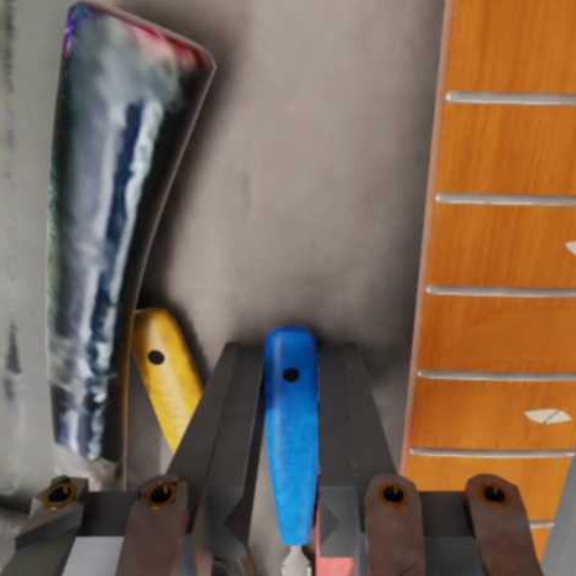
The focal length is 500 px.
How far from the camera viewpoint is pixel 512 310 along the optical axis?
0.122m

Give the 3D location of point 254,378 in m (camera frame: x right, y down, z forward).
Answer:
(-0.009, 0.025, 0.143)

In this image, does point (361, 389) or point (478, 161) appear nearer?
point (478, 161)

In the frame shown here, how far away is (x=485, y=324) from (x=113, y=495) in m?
0.092

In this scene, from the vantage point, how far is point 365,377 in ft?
0.461

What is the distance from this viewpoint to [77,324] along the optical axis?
13.0 centimetres

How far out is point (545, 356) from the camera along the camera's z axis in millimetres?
127

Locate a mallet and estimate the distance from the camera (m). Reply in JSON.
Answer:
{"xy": [110, 198], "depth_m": 0.114}

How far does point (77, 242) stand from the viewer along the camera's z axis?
120 mm

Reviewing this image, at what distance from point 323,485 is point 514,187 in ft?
0.252

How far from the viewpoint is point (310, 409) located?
161 millimetres

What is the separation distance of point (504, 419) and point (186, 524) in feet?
0.286

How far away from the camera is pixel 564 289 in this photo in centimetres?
11.8

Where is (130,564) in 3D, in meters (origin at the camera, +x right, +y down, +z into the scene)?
(-0.026, 0.045, 0.087)

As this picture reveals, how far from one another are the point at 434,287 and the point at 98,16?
0.092 meters

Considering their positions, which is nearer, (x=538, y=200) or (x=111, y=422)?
(x=538, y=200)

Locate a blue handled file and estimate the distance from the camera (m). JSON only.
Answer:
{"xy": [282, 413], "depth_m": 0.161}

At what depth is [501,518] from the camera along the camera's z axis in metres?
0.093
